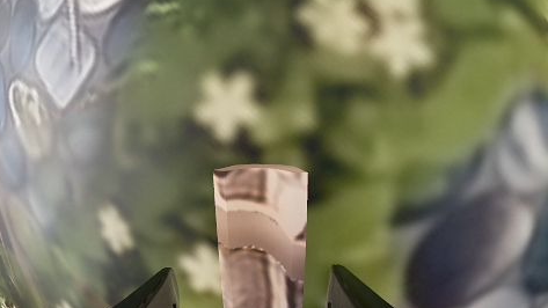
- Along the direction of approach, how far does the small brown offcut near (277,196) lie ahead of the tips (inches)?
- 0.6 in
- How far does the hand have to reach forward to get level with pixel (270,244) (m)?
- 0.014 m
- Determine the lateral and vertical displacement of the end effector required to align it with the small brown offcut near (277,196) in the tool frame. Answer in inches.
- right by 0.3 in, up by 1.0 in
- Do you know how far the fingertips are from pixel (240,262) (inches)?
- 0.5 in
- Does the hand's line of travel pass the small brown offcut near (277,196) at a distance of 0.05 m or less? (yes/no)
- yes
